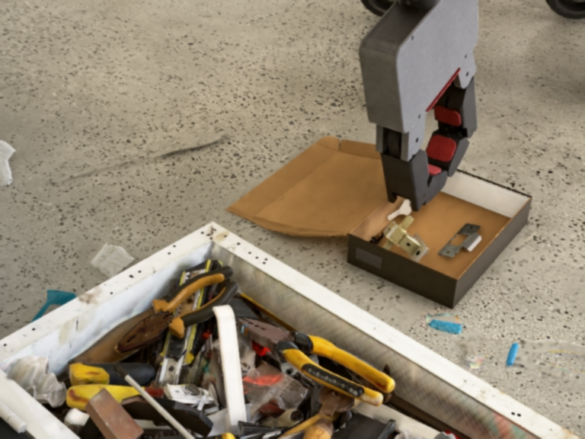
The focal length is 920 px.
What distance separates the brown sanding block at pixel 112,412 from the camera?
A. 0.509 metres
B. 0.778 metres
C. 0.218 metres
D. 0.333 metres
B

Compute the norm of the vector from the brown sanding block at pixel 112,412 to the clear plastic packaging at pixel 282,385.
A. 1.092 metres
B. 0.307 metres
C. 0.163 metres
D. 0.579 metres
C

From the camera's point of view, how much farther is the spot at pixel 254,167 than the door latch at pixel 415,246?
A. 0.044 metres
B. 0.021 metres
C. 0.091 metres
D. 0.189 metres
D

